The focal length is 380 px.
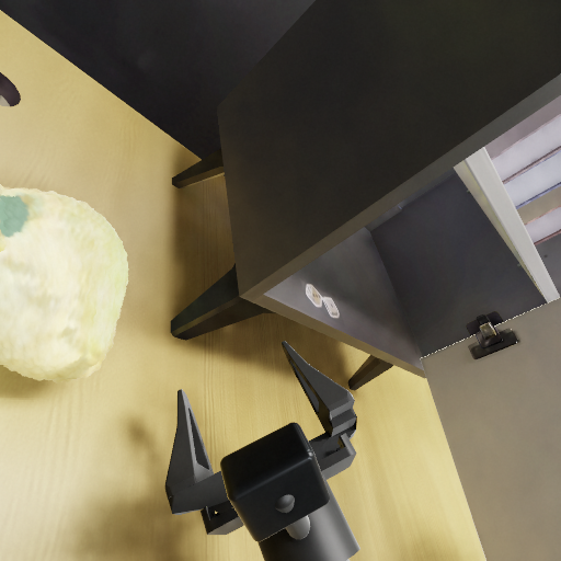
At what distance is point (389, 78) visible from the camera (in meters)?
0.298

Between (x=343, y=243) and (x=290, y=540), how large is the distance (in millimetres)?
429

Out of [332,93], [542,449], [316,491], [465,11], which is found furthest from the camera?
[542,449]

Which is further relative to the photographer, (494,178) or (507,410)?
(507,410)

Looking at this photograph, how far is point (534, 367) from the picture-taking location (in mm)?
455

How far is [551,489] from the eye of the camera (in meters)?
0.384

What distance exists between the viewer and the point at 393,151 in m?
0.267

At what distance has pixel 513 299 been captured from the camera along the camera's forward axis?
1.754ft

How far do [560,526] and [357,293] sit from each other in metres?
0.316

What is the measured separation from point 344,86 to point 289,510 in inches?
12.87

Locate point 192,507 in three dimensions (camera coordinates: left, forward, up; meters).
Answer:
(0.053, 0.227, -0.137)

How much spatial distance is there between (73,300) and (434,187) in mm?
638

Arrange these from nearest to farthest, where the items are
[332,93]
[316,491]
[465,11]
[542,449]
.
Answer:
[316,491] < [465,11] < [332,93] < [542,449]

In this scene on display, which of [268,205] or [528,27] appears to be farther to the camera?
[268,205]

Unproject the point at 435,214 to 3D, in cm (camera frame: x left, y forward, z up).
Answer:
(-27.6, 66.7, 11.8)

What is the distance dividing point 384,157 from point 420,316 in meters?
0.408

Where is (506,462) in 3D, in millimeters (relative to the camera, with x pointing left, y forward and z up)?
(-255, 423, -206)

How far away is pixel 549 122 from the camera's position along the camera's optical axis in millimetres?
323

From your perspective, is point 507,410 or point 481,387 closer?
point 507,410

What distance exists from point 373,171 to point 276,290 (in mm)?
138

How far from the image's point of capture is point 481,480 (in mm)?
431

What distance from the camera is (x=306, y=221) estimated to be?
30.3 centimetres

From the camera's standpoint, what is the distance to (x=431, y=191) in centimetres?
69.0
